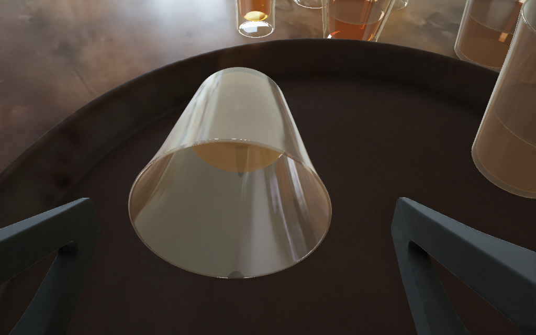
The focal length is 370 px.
Operator: How wide does the plain glass at <241, 158> measure? Report lengths in centimetres. Round it. Format: JSON
Robot: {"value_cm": 7}
Operator: Can you tell how far the plain glass at <241, 158> is from the camera? Report lengths in centimetres. Round it. Format: JSON
Robot: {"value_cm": 20}
